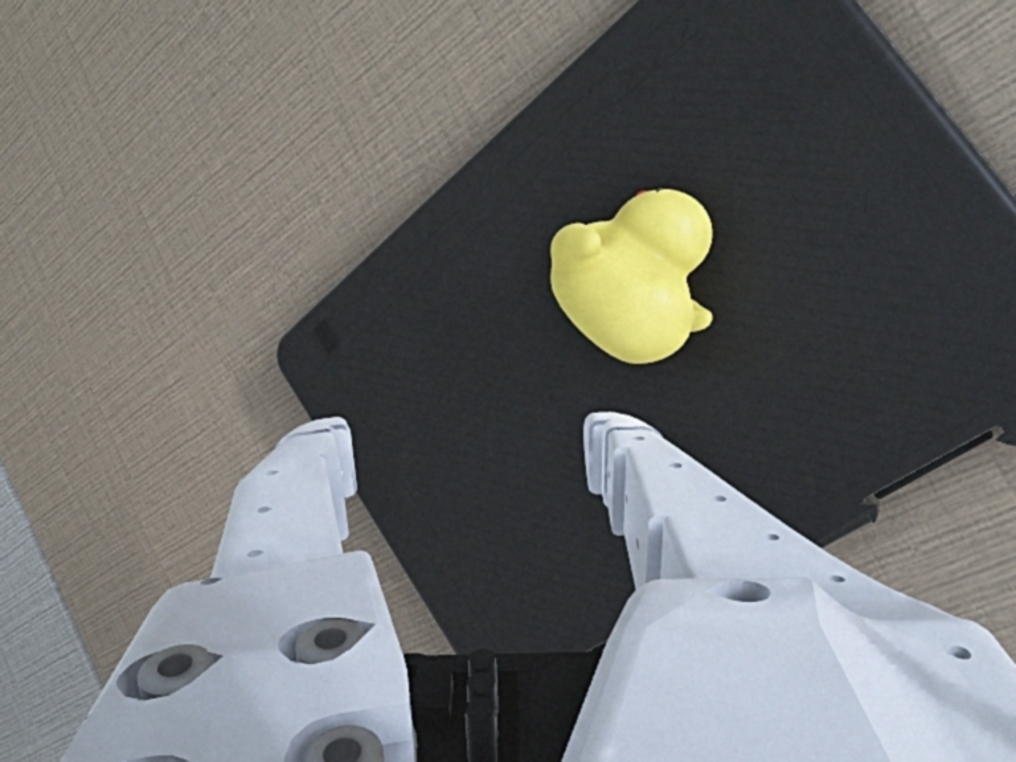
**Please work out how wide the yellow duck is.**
2.8 centimeters

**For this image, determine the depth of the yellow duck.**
14.1 centimeters

